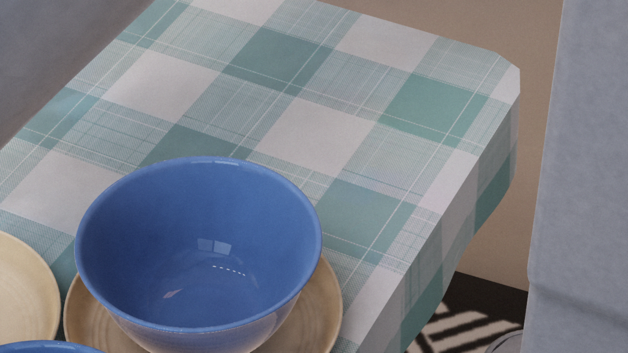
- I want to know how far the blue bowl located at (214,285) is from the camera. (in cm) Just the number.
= 110.6
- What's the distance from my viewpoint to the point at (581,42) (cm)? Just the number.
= 69.2
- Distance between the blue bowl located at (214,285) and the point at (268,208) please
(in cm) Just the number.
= 7.3
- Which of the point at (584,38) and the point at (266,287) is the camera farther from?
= point at (266,287)
